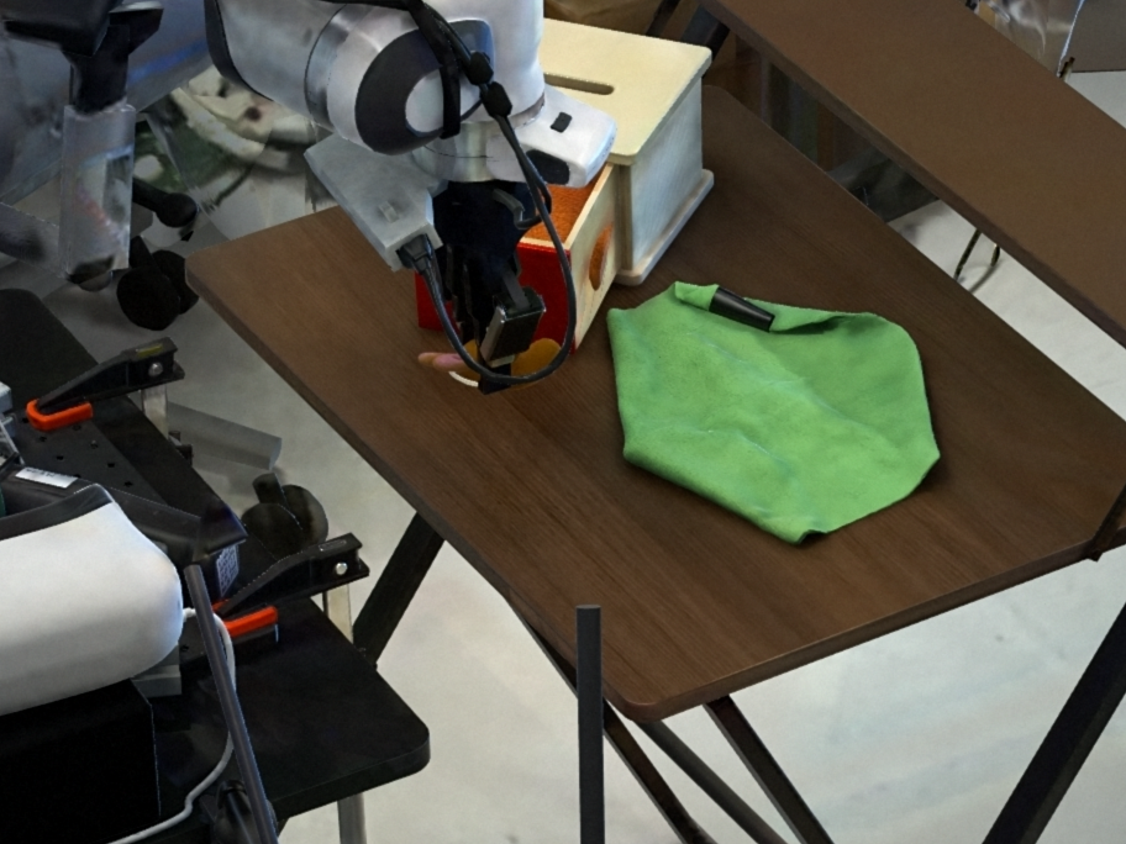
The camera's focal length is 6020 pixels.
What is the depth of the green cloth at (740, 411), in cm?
427.9
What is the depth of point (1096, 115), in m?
4.16
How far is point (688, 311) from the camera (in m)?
4.20
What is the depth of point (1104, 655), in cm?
401.5
